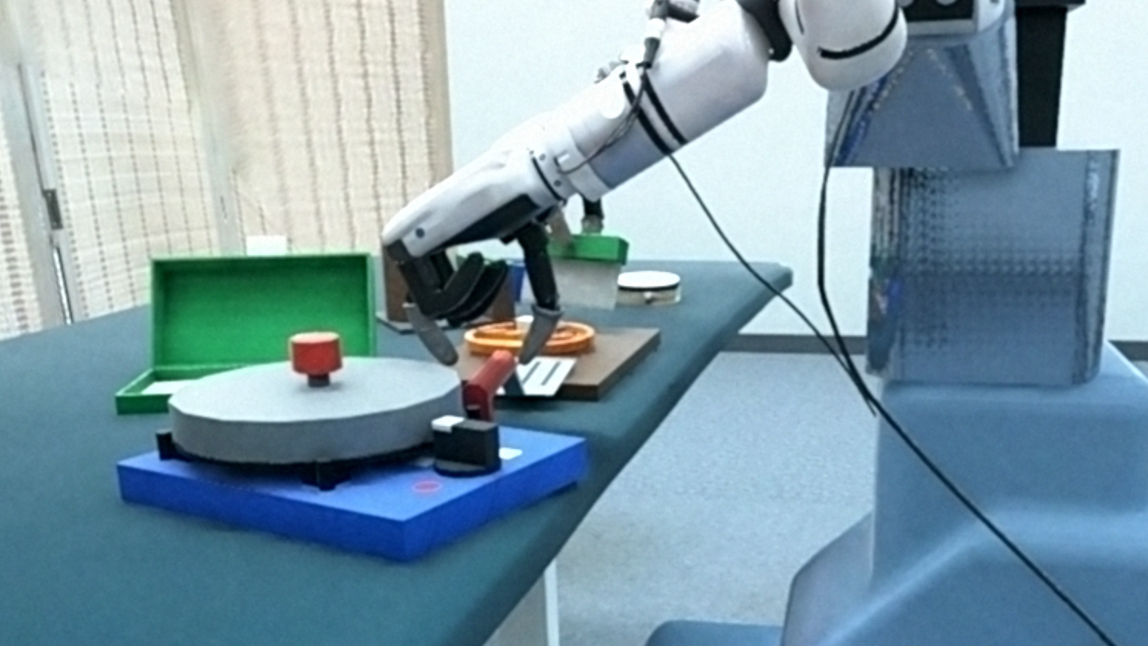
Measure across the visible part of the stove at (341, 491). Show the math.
Actual size ≈ 23.9 cm
Endpoints: (151, 506), (586, 473)
Apparent size = √((586 - 151)² + (506 - 473)²) = 436 px
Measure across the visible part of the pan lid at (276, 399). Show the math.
Actual size ≈ 15.4 cm
Endpoints: (169, 408), (461, 385)
Apparent size = √((461 - 169)² + (408 - 385)²) = 293 px
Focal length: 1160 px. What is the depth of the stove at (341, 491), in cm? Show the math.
Distance = focal length · actual size / apparent size = 1160 · 23.9 / 436 = 63.6 cm
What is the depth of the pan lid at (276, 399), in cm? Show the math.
Distance = focal length · actual size / apparent size = 1160 · 15.4 / 293 = 61.0 cm
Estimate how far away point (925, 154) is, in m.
0.81
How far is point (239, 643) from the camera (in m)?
0.47
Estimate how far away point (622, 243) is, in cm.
102.6
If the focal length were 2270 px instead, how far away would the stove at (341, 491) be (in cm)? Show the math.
Distance = focal length · actual size / apparent size = 2270 · 23.9 / 436 = 124.4 cm
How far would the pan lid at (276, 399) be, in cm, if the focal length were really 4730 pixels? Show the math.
Distance = focal length · actual size / apparent size = 4730 · 15.4 / 293 = 248.6 cm
